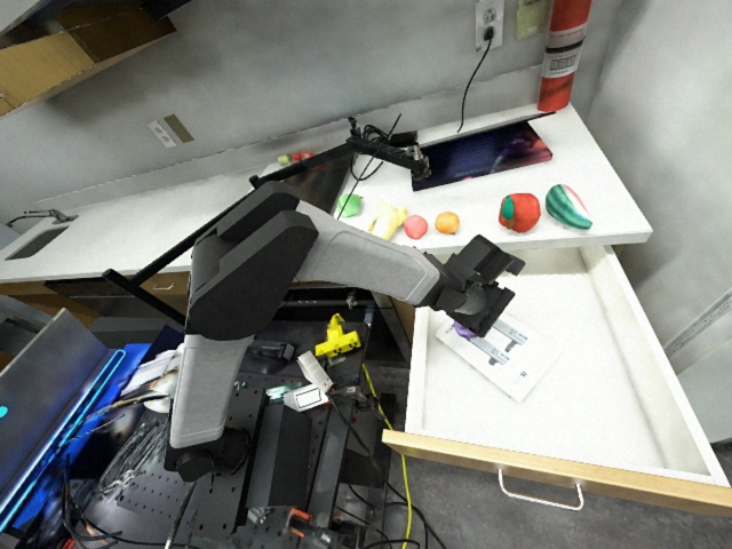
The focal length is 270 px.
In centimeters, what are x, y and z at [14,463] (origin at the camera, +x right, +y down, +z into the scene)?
(-73.3, 39.5, 55.6)

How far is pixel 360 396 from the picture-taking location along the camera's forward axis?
551mm

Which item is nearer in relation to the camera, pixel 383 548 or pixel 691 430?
pixel 691 430

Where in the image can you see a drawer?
(623, 445)

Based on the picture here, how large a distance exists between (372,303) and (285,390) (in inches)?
14.10

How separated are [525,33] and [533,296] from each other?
2.449 ft

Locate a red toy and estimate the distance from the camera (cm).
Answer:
(517, 219), 52.6 cm

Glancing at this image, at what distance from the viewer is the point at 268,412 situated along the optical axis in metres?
0.482

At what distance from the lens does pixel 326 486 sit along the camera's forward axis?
496mm

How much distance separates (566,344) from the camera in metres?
0.546

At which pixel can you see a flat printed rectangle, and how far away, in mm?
[514,348], 570 mm

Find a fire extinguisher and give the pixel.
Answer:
[556, 49]

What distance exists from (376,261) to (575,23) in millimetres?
869

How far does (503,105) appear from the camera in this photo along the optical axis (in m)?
0.889

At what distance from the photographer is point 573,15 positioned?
0.643m

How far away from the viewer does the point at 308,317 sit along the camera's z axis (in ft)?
3.331

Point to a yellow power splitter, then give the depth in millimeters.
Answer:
(339,336), 652 millimeters

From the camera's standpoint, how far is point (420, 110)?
94.7cm

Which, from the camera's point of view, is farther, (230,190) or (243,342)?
(230,190)

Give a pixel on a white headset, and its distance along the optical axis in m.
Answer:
(169, 359), 0.655 m

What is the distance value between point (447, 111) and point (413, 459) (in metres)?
1.344

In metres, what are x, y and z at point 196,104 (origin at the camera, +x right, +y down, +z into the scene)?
(-0.702, -0.702, 1.103)
